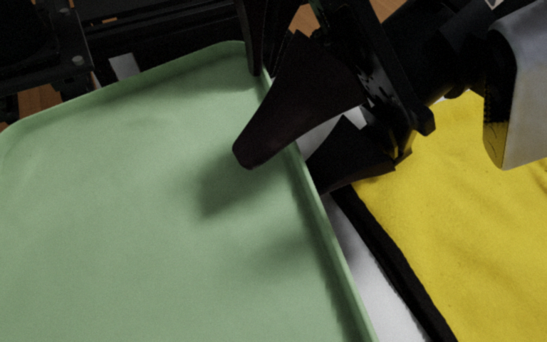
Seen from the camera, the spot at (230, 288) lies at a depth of 185 mm.
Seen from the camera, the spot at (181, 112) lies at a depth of 271 mm.
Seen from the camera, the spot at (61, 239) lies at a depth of 230 mm.
